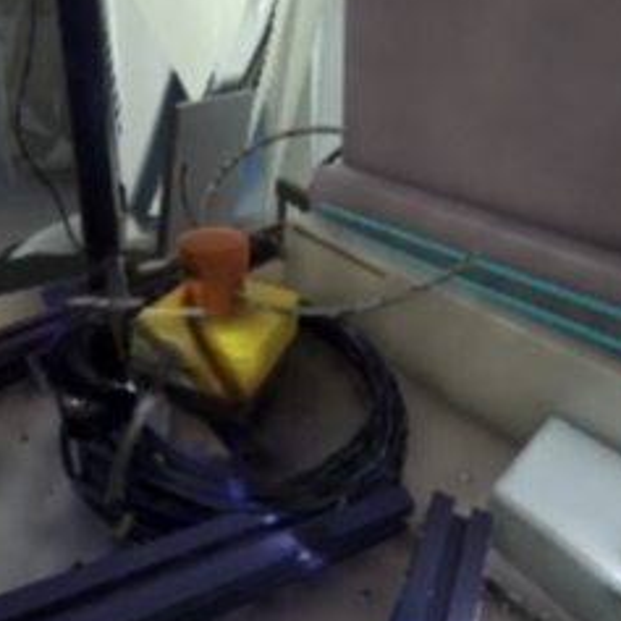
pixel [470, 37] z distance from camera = 228 mm
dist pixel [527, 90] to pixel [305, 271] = 202 mm
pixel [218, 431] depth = 261 mm
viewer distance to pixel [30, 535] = 210 mm
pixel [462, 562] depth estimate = 186 mm
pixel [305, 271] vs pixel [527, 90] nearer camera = Pixel [527, 90]
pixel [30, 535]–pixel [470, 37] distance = 324 mm
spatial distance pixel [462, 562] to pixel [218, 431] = 133 mm
